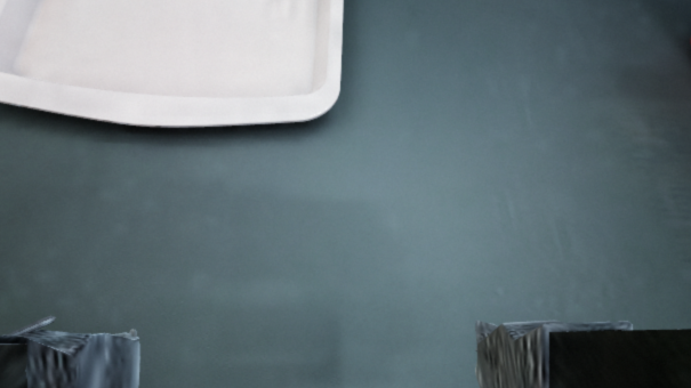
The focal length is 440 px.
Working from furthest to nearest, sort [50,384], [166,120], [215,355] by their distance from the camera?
[166,120] → [215,355] → [50,384]

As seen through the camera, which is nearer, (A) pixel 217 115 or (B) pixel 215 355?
(B) pixel 215 355

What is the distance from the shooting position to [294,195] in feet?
0.574

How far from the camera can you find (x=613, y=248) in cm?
18.1

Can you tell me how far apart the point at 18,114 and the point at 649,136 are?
0.906 feet

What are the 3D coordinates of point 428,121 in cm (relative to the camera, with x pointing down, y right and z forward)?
(-3.3, 3.7, 19.9)

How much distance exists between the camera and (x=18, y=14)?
0.190m

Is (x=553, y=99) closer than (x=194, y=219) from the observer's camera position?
No

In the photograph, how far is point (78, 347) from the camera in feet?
0.226

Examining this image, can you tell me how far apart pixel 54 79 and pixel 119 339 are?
14.9 cm

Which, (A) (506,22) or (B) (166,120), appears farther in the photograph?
(A) (506,22)

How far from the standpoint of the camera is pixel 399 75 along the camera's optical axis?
208mm

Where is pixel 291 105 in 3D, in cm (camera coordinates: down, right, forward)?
(-3.6, -2.2, 18.0)

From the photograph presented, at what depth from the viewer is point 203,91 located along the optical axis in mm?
189

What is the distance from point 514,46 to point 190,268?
0.187m

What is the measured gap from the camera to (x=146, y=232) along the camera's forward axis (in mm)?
162

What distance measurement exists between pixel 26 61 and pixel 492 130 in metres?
0.203

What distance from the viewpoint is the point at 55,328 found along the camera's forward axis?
14.4 cm

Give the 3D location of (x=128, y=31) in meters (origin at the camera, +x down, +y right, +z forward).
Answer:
(-0.073, -0.097, 0.197)

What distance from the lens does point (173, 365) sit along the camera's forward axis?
0.143 meters

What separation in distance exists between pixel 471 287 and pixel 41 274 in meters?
0.152

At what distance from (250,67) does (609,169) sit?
6.55 inches

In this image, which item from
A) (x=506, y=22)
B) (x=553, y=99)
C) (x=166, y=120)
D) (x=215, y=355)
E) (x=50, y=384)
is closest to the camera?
(x=50, y=384)
